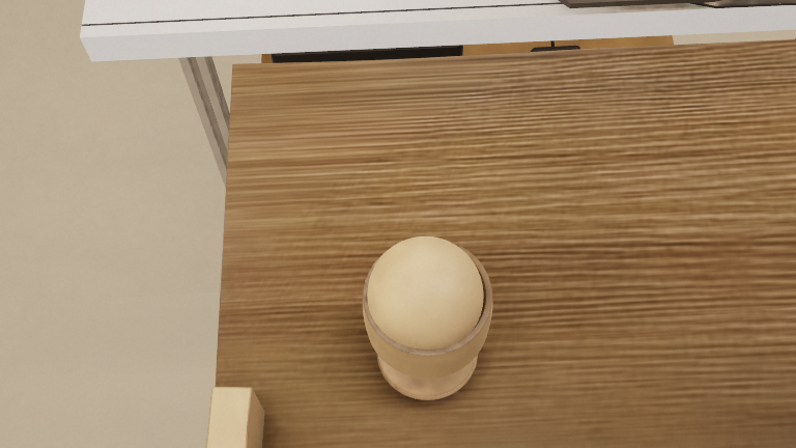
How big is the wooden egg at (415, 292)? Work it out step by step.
True size ≈ 4.0 cm
Opposite edges: (368, 292), (482, 292)
Apparent size = 482 - 368 = 114 px
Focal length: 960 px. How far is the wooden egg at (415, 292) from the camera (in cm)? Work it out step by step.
Distance from the camera = focal length × true size / apparent size = 960 × 4.0 / 114 = 33.7 cm
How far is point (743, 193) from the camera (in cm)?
42.8
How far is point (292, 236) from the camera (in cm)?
42.4
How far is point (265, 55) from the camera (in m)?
1.167
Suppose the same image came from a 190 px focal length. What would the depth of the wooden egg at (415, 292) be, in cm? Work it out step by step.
Distance from the camera = focal length × true size / apparent size = 190 × 4.0 / 114 = 6.7 cm
